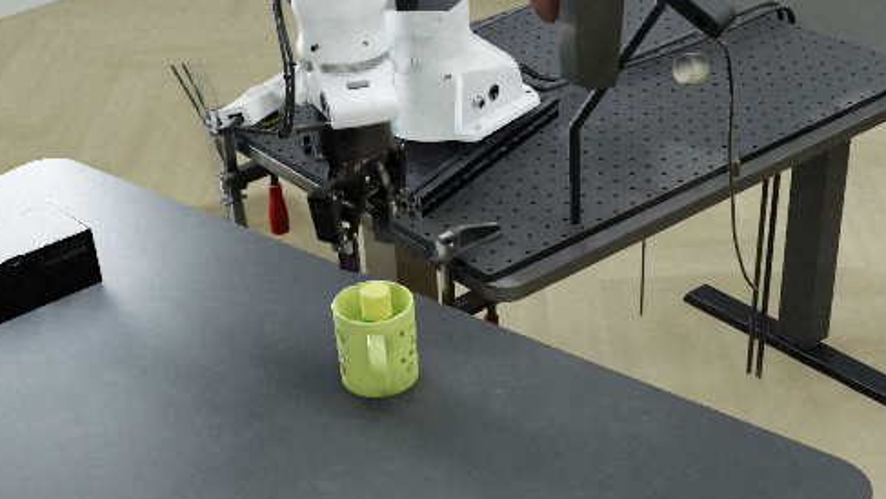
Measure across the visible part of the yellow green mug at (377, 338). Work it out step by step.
Actual size ≈ 8.4 cm
Edge pixels: (336, 341), (416, 336)
Size in pixels = √((416 − 336)² + (341 − 336)²) = 80 px
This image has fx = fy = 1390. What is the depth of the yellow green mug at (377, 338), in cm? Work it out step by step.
Depth = focal length × actual size / size in pixels = 1390 × 8.4 / 80 = 145.9 cm
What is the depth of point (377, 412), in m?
1.463
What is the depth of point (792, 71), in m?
2.133
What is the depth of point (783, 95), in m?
2.059
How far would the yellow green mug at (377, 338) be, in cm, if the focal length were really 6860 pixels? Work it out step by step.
Depth = focal length × actual size / size in pixels = 6860 × 8.4 / 80 = 720.3 cm
